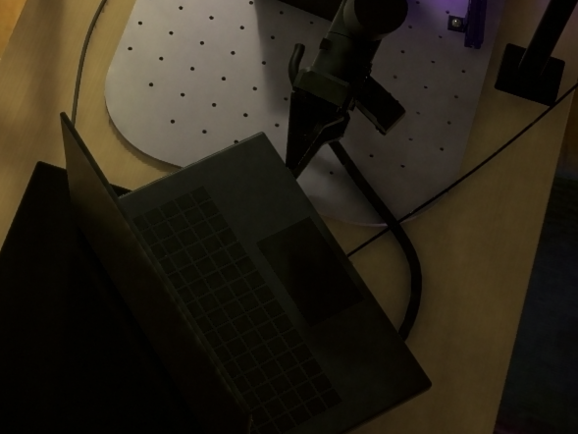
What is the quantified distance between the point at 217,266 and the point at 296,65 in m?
0.31

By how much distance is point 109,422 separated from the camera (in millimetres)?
1757

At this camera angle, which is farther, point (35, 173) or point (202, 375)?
point (35, 173)

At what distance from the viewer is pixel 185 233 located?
185.0 cm

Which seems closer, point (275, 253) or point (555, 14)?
point (275, 253)

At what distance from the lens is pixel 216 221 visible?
73.29 inches

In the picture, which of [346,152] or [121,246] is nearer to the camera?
[121,246]

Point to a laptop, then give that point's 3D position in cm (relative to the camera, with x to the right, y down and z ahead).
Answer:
(291,344), at (0.3, 13.0, 180.8)

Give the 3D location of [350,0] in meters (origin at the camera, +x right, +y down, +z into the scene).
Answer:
(0.064, -0.226, 1.838)

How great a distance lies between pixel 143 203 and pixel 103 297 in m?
0.11

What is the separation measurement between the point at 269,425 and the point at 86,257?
264mm

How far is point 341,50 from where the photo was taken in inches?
74.13

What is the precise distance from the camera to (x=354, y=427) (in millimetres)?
1779

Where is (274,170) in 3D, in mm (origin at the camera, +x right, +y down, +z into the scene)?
(-16, -50, 1902)

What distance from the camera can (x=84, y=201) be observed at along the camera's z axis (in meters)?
1.73

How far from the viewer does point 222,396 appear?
1.58 meters

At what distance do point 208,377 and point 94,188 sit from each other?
21.1 centimetres

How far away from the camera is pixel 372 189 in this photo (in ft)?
6.58
